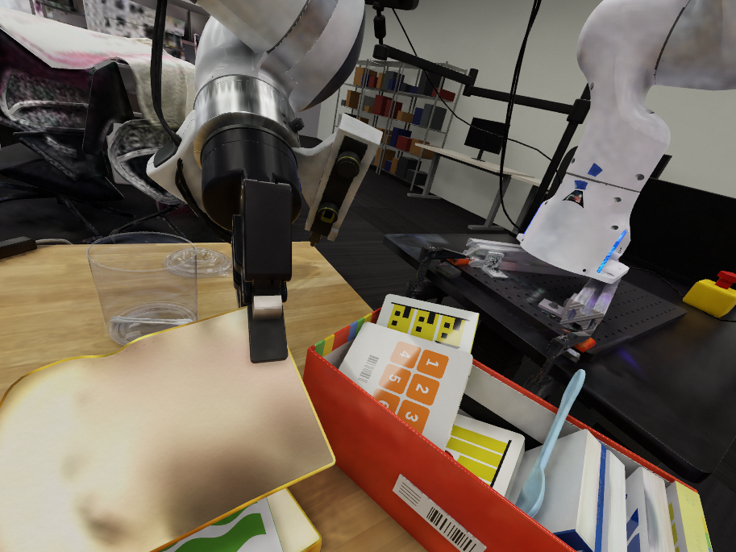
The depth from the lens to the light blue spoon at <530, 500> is 201 millimeters.
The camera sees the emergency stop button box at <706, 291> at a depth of 721 millimeters.
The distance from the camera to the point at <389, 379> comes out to 260 millimeters.
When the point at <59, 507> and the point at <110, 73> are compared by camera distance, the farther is the point at <110, 73>.
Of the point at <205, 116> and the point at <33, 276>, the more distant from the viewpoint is the point at <33, 276>.
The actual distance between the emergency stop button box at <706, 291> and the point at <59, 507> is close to 1083 millimeters.
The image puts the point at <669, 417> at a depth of 366 millimeters.
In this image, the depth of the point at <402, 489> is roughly 217 millimeters.
